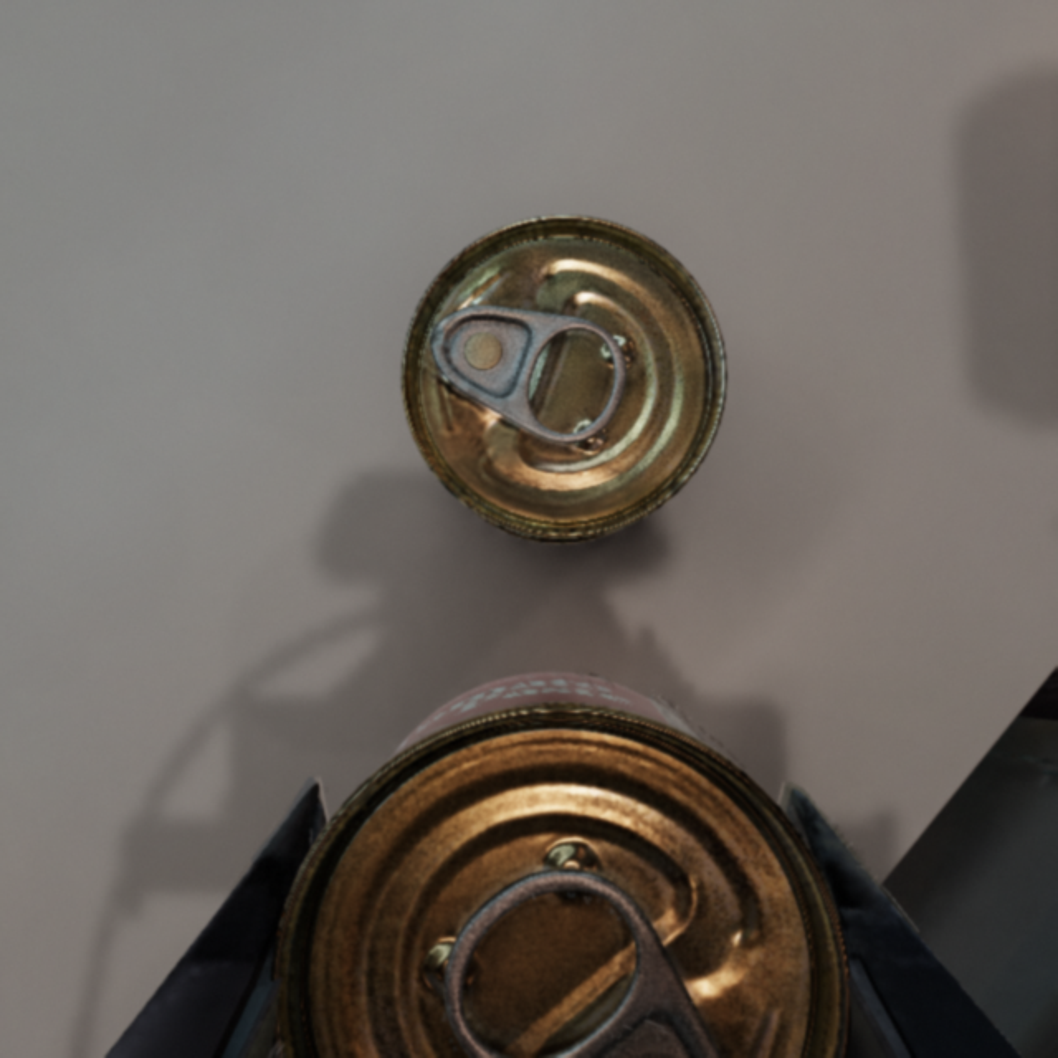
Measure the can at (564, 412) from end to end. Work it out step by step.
Physical size ≈ 5.4 cm
Endpoints: (564, 214), (564, 538)
Apparent size = 538 - 214 = 324 px
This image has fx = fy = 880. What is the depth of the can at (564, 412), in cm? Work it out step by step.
Distance from the camera = focal length × physical size / apparent size = 880 × 5.4 / 324 = 14.7 cm
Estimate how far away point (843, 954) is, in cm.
8.2
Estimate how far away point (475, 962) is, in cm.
8.6
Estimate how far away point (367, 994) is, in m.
0.086
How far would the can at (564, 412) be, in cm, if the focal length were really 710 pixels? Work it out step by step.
Distance from the camera = focal length × physical size / apparent size = 710 × 5.4 / 324 = 11.8 cm
